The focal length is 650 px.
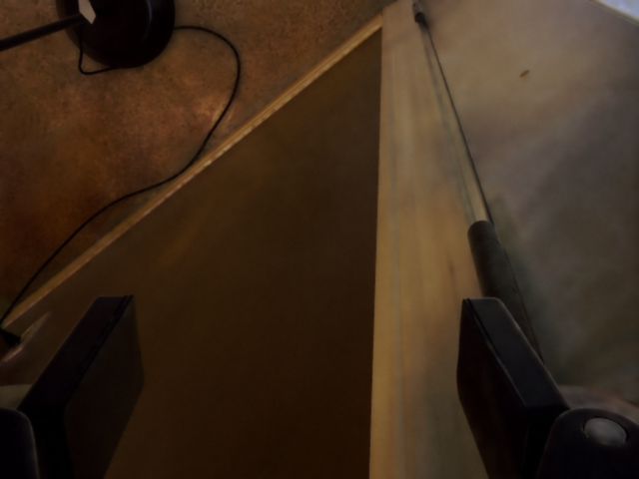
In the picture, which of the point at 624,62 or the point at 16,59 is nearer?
the point at 624,62

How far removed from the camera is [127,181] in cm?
139.5

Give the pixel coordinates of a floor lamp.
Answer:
(96, 33)

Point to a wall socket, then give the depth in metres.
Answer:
(23, 342), 1.123 metres

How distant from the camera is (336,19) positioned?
1201 mm

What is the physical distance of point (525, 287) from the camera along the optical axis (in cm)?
28.2

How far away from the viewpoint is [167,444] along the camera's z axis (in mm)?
403

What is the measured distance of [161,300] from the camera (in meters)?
0.703

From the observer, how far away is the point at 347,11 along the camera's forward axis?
119.2cm

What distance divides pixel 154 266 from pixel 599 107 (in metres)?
0.649

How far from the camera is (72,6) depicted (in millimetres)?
1188

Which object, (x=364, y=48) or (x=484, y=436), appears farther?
(x=364, y=48)

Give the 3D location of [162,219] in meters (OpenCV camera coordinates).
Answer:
(-0.284, -0.037, 1.166)

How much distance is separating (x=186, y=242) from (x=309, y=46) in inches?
21.71

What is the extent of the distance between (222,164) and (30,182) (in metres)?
0.515

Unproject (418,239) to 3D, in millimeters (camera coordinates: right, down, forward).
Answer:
(55, 0, 355)

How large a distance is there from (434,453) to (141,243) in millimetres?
959

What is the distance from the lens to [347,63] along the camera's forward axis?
1.085m

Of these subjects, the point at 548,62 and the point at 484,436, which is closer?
the point at 484,436
